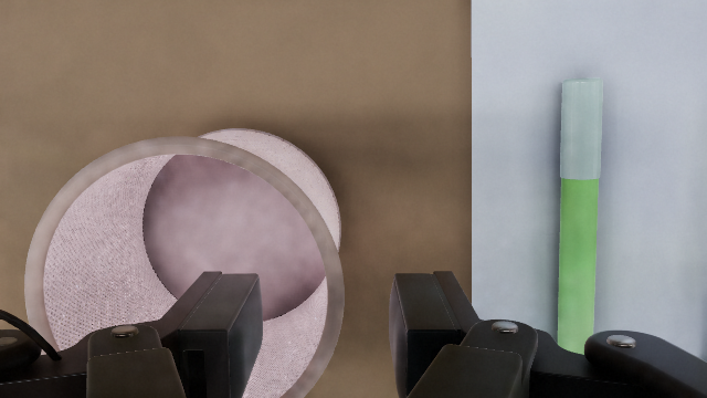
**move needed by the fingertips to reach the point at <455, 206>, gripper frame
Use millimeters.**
Right by 50 mm, up by 12 mm, forward by 103 mm.

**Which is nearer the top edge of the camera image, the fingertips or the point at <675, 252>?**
The point at <675, 252>.

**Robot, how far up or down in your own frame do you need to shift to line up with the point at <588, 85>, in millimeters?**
Up by 61 mm.

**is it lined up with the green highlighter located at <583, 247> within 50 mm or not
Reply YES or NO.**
NO.

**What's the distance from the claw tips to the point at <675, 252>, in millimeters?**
Approximately 174 mm.

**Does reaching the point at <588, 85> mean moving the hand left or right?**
Right.

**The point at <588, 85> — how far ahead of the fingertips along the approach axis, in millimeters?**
Approximately 84 mm.

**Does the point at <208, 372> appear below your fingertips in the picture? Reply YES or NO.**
YES.

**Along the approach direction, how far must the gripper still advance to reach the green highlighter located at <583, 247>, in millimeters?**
Approximately 86 mm.

